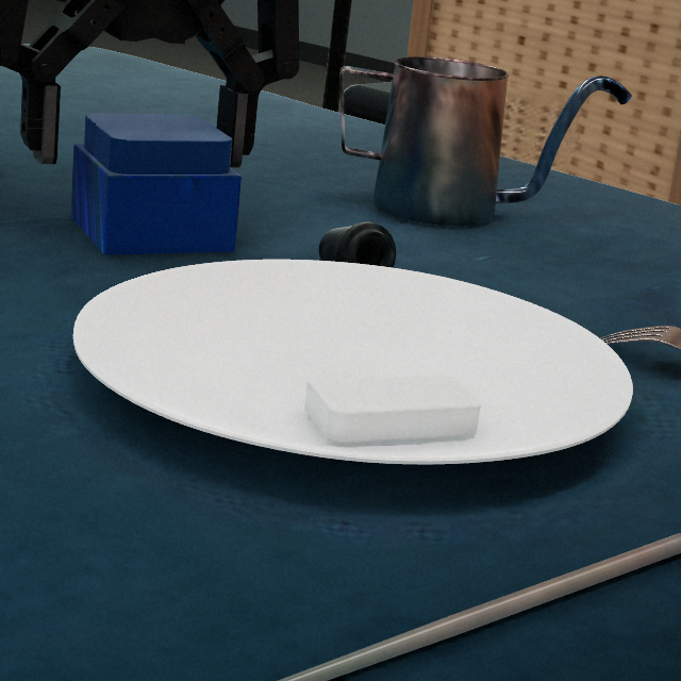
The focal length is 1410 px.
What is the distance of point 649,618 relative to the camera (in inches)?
15.46

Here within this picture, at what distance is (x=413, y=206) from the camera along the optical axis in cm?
77.0

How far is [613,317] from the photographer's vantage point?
651 mm

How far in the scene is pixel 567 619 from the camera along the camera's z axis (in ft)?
1.271

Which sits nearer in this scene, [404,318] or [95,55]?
[404,318]

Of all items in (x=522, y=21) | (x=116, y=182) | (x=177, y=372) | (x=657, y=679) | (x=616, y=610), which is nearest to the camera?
(x=657, y=679)

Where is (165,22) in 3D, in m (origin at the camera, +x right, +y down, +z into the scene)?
(-0.081, -0.147, 0.652)

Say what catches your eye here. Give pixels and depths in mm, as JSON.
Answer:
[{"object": "blue block", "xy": [127, 181], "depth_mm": 650}, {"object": "metal pitcher", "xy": [458, 154], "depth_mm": 760}, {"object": "thin stick", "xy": [383, 647], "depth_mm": 356}, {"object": "silver fork", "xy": [670, 332], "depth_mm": 587}, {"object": "white eraser block", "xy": [433, 409], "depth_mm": 484}]

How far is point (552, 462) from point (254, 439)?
11.5cm

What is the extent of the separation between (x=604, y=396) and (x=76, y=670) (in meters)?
0.241

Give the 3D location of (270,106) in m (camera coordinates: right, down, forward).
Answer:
(-0.052, -0.175, 1.053)

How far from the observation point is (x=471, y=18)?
179.9 centimetres

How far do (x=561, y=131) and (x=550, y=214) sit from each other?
6.0 centimetres

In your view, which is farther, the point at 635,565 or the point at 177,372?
the point at 177,372

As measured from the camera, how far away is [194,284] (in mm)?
586

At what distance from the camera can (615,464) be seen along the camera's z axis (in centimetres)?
49.2

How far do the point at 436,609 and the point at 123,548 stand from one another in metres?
0.090

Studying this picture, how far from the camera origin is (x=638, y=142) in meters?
1.614
